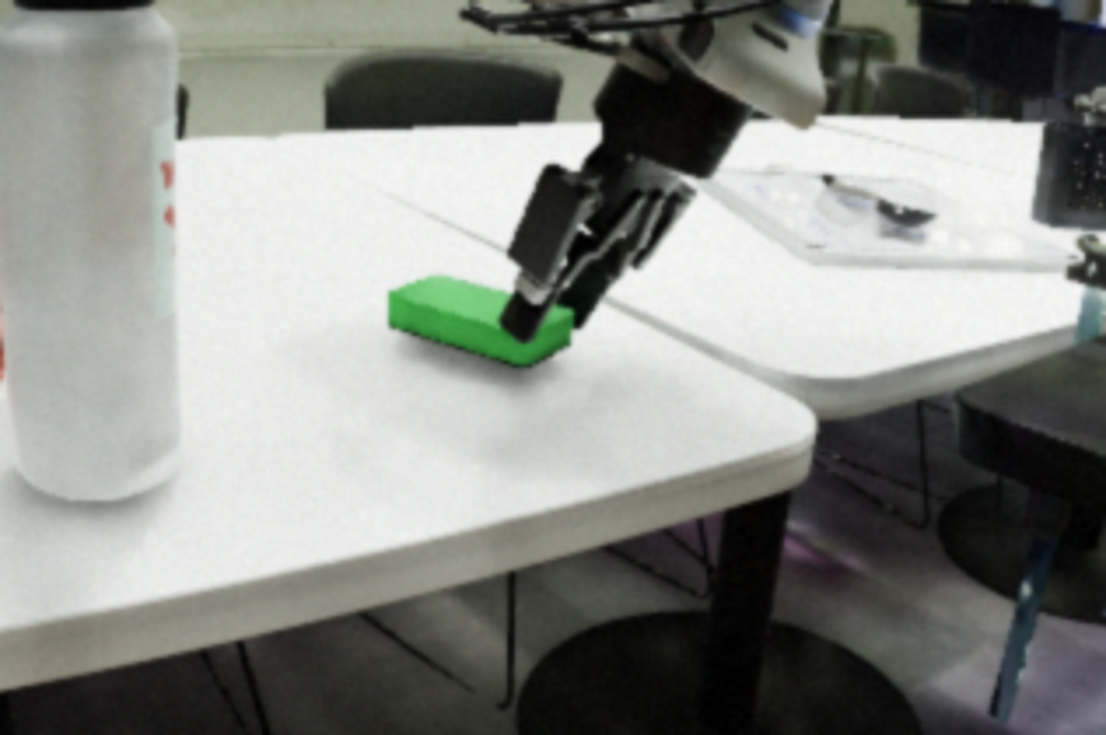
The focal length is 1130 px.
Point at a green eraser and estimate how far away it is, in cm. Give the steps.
Location: (414, 302)
Edges: (388, 294), (570, 346)
Apparent span = √((570 - 388)² + (346 - 294)²) = 189 px
Real span ≈ 11.1 cm
Distance = focal length × real span / apparent span = 1130 × 11.1 / 189 = 66.4 cm
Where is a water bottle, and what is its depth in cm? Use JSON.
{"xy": [89, 117], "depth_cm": 39.8}
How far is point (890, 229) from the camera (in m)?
1.029
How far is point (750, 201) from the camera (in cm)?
109.7
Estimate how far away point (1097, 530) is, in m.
1.939
